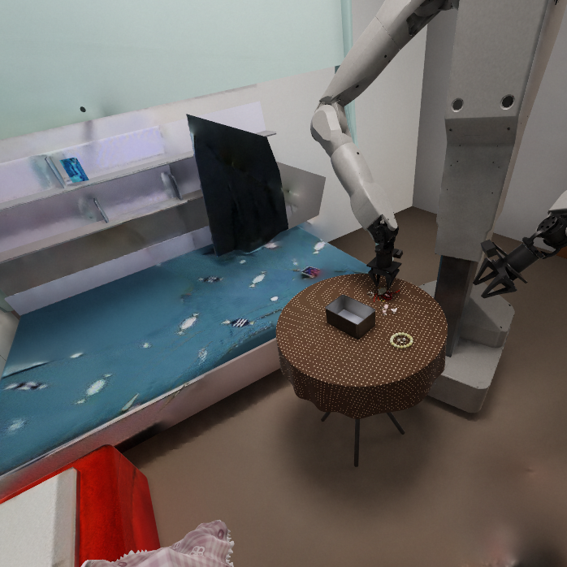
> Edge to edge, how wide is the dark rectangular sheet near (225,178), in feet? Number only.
1.7
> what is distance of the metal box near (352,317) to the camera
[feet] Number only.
3.7
